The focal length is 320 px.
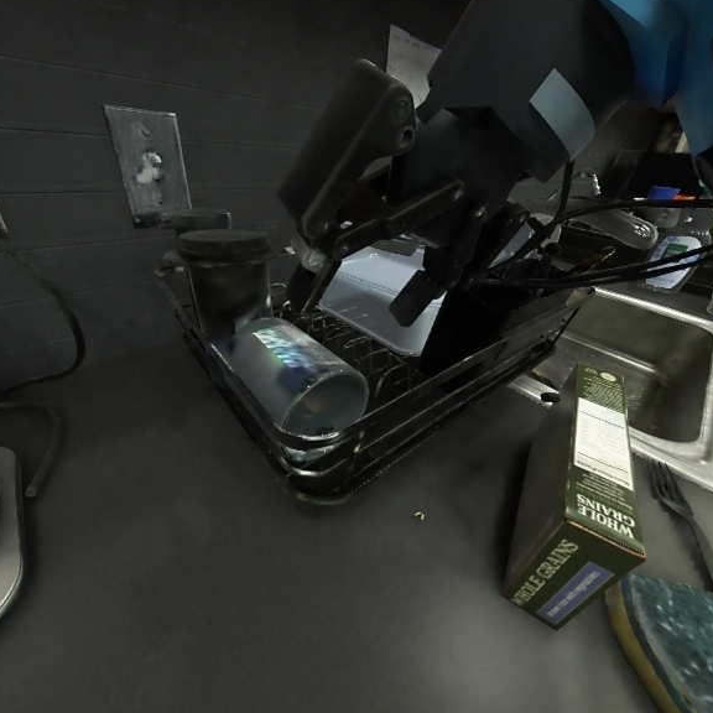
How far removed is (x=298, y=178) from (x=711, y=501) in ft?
1.406

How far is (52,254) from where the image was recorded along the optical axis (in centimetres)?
31.1

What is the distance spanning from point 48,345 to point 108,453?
0.542ft

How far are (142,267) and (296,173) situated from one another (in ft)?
1.113

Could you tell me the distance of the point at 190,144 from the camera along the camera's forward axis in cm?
34.7

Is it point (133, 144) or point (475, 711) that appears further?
point (133, 144)

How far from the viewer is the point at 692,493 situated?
0.303 meters

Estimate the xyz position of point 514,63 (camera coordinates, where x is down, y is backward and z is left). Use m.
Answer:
(-0.101, -0.108, -0.054)

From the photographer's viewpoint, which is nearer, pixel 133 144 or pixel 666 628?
pixel 666 628

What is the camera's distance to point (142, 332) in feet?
1.327

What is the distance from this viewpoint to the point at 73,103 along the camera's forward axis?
27.5 centimetres

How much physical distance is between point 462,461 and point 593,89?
0.276 metres

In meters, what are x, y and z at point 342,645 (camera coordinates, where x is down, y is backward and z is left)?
(0.166, -0.191, 0.009)

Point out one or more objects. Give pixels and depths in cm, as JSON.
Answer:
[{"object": "dark cord", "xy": [55, 426], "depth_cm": 29.1}, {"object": "dish rack", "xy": [305, 443], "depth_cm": 15.7}]

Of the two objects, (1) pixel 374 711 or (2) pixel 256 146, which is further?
(2) pixel 256 146

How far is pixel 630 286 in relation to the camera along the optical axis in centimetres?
80.6

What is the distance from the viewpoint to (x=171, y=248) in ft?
1.255

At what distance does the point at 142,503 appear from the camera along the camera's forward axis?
0.815 ft
